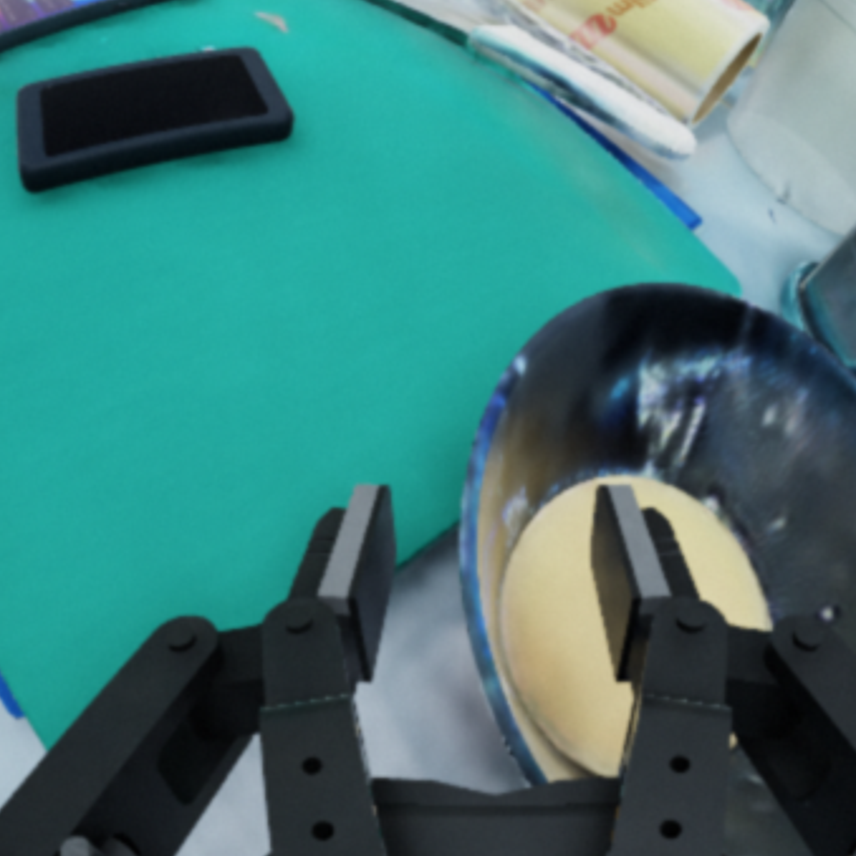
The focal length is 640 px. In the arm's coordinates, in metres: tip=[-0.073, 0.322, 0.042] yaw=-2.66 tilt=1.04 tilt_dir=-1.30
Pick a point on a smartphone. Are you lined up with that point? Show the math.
Smartphone: at (21, 3)
Where the gripper would land if lowered vertically: (481, 544)
Gap right in the picture ~ -0.242 m
Gap up in the picture ~ 0.243 m
Picture right, in the arm's axes = (cos(yaw), sin(yaw)) = (cos(-2.66), sin(-2.66)) = (-0.886, -0.463)
Picture up, in the arm's axes = (-sin(yaw), cos(yaw)) = (0.463, -0.886)
Move = gap right * picture right + gap up * picture up = -0.242 * (-0.886, -0.463) + 0.243 * (0.463, -0.886) = (0.327, -0.103) m
Target = tip + move = (-0.073, 0.322) + (0.327, -0.103) = (0.254, 0.219) m
Distance to move = sqrt(0.327**2 + (-0.103)**2) = 0.343 m
Lined up (within 0.02 m)? 0.343 >= 0.02, so no
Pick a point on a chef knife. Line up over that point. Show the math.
Chef knife: at (496, 31)
Where the gripper would land if lowered vertically: (481, 544)
Gap right in the picture ~ 0.012 m
Gap up in the picture ~ 0.292 m
Picture right, in the arm's axes = (cos(yaw), sin(yaw)) = (cos(-2.66), sin(-2.66)) = (-0.886, -0.463)
Picture up, in the arm's axes = (-sin(yaw), cos(yaw)) = (0.463, -0.886)
Move = gap right * picture right + gap up * picture up = 0.012 * (-0.886, -0.463) + 0.292 * (0.463, -0.886) = (0.125, -0.264) m
Target = tip + move = (-0.073, 0.322) + (0.125, -0.264) = (0.052, 0.058) m
Distance to move = sqrt(0.125**2 + (-0.264)**2) = 0.292 m
Lined up before moving (within 0.02 m)? 0.292 >= 0.02, so no
